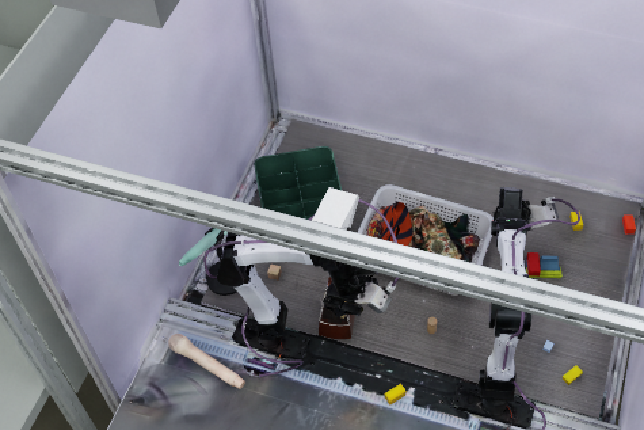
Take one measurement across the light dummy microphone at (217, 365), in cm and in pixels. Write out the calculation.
Real size ≈ 23.6 cm
Endpoints: (169, 337), (245, 382)
Size in pixels = sqrt((245 - 169)^2 + (382 - 337)^2) = 88 px
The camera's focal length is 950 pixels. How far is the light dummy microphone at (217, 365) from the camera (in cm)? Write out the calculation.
Depth = focal length * real size / size in pixels = 950 * 23.6 / 88 = 254.8 cm
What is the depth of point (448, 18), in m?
2.52
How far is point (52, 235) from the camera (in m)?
1.92
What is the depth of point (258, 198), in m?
2.82
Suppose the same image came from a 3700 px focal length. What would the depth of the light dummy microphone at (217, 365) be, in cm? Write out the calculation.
Depth = focal length * real size / size in pixels = 3700 * 23.6 / 88 = 992.3 cm
